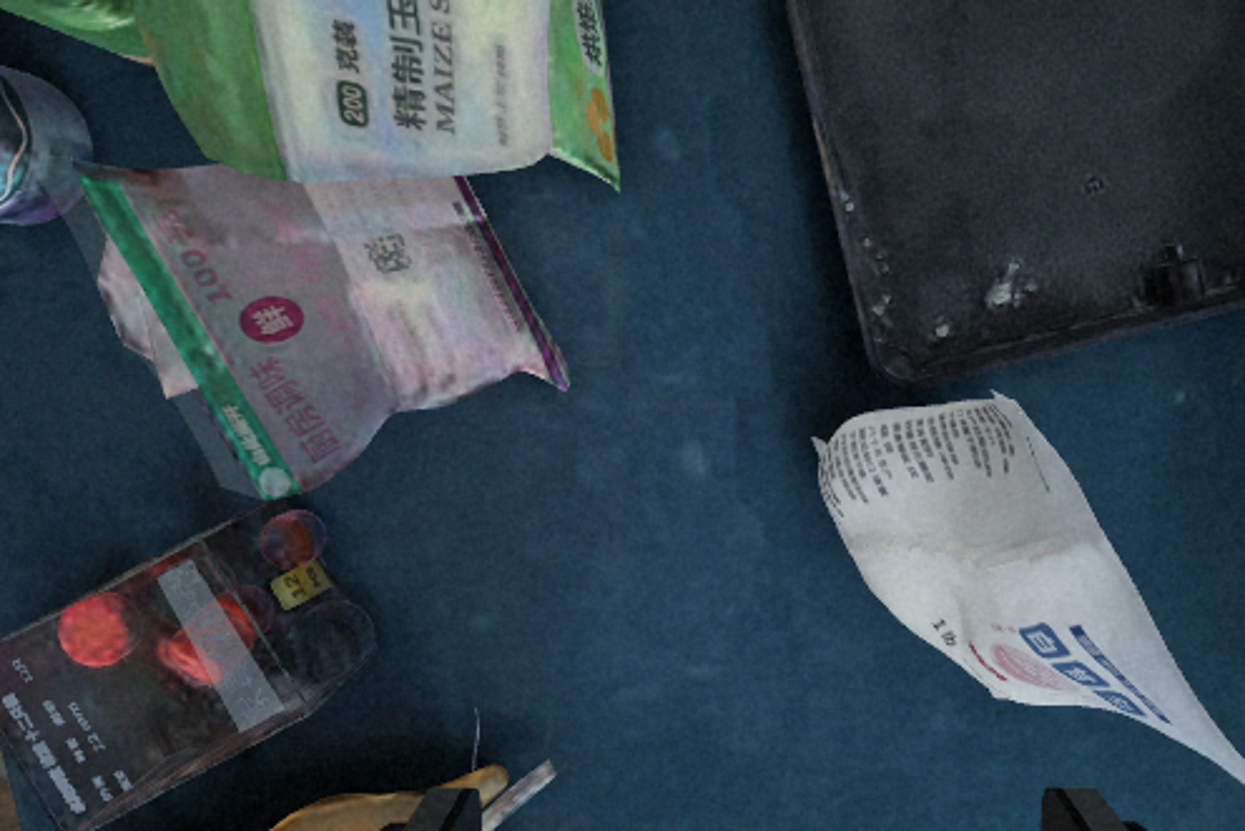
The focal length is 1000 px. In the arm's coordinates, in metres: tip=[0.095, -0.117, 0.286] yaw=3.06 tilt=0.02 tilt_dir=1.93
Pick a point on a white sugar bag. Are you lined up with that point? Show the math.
White sugar bag: at (1007, 603)
Spot straight below the gripper: (734, 480)
Offset right in the picture ≈ 0.087 m
Offset up in the picture ≈ -0.015 m
Picture right, in the arm's axes = (cos(yaw), sin(yaw)) = (cos(3.06), sin(3.06)) = (-0.997, 0.082)
Picture up, in the arm's axes = (-sin(yaw), cos(yaw)) = (-0.082, -0.997)
Move = offset right · picture right + offset up · picture up = 0.087 · (-0.997, 0.082) + (-0.015) · (-0.082, -0.997) = (-0.086, 0.022) m
New position = tip + move = (0.095, -0.117) + (-0.086, 0.022) = (0.009, -0.095) m
Length of the move = √((-0.086)² + 0.022²) = 0.089 m
Lined up (within 0.02 m)? 0.089 ≥ 0.02, so no
